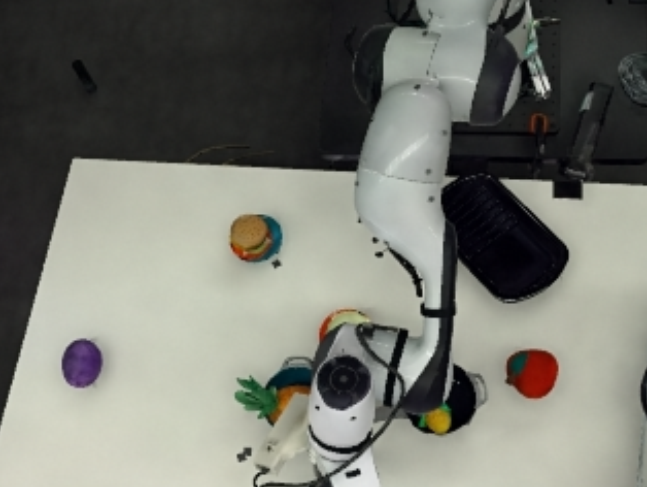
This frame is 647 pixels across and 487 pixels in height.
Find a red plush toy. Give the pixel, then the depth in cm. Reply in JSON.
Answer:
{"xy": [536, 376], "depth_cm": 117.3}

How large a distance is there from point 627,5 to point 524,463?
905 millimetres

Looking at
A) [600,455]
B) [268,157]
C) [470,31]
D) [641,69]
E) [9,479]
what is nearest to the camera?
[470,31]

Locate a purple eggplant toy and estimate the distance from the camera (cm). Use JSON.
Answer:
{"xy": [85, 355], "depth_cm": 130.7}

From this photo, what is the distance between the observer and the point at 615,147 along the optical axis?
139.9 cm

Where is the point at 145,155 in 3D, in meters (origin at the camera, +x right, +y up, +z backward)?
(-0.585, 0.281, -2.473)

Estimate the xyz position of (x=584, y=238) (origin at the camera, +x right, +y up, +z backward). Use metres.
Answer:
(0.453, 0.005, -1.339)

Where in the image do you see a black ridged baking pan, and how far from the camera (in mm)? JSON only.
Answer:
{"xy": [481, 221], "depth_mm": 1376}

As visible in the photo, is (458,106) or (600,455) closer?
(458,106)

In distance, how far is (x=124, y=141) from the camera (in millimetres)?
2508

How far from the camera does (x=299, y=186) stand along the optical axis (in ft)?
4.786

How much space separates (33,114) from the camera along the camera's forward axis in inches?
102.68

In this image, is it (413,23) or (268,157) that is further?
(268,157)

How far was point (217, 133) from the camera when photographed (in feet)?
8.107

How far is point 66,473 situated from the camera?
1.278 metres

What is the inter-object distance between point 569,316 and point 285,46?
5.261 ft

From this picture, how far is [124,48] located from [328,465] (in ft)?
6.779

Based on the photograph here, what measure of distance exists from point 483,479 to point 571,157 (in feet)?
1.908

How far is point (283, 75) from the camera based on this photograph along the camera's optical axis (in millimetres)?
2530

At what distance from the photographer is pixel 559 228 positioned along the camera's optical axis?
4.438 ft
